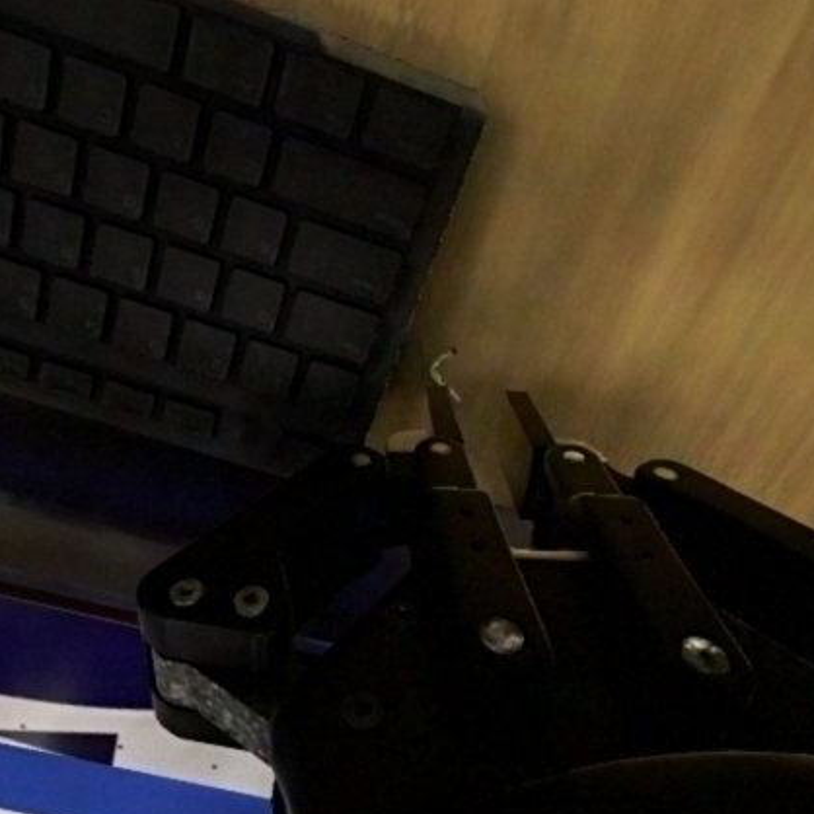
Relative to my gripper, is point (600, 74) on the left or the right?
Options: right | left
right
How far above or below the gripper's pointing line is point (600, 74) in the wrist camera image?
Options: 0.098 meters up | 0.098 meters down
0.098 meters up
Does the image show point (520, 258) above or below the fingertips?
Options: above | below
above
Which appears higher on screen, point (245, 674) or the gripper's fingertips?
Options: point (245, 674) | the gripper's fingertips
the gripper's fingertips
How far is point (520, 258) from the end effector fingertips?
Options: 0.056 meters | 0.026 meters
0.056 meters
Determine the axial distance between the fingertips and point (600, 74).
0.030 meters.
